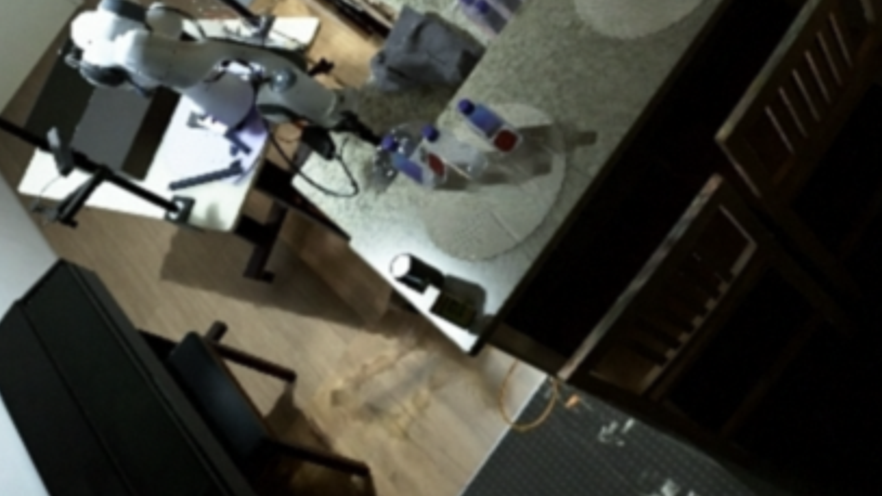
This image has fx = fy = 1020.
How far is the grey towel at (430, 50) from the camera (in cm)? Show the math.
Physical span ≈ 19.8 cm
Opposite edges: (406, 90), (445, 26)
Span in the image = √((445 − 406)² + (90 − 26)²) = 75 px
Depth = focal length × physical span / span in the image = 1020 × 19.8 / 75 = 269.3 cm
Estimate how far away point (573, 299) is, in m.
2.460
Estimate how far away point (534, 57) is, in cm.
235.8
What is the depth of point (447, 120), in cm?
242.8
